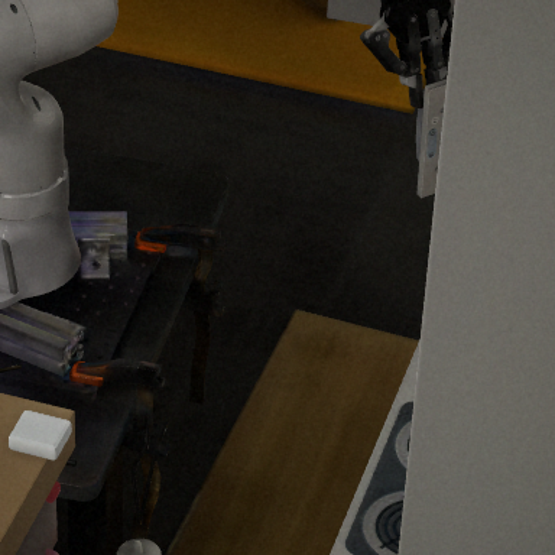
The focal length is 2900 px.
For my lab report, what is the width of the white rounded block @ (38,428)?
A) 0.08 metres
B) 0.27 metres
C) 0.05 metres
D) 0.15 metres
C
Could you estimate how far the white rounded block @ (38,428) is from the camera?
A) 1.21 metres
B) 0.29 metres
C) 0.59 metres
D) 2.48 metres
D
